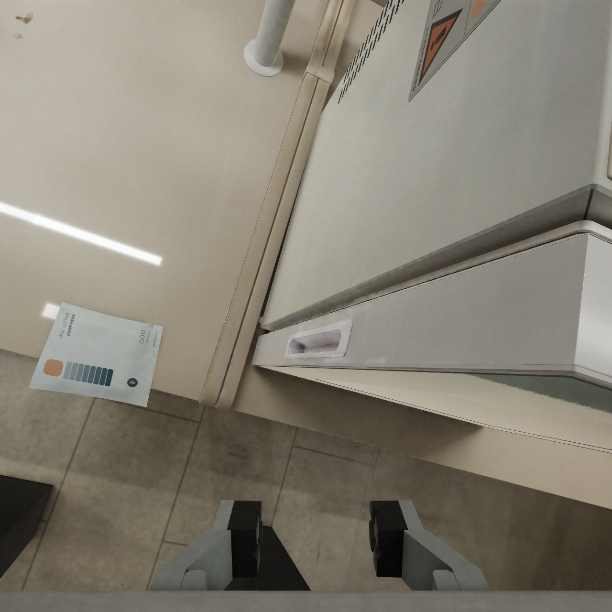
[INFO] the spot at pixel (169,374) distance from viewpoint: 502 millimetres.
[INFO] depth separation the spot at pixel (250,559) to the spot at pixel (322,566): 1262 millimetres.
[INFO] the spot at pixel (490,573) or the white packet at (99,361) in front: The white packet at (99,361).
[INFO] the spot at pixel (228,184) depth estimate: 557 millimetres.
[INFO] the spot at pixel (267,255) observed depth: 535 millimetres.
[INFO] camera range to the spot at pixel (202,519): 1301 millimetres.
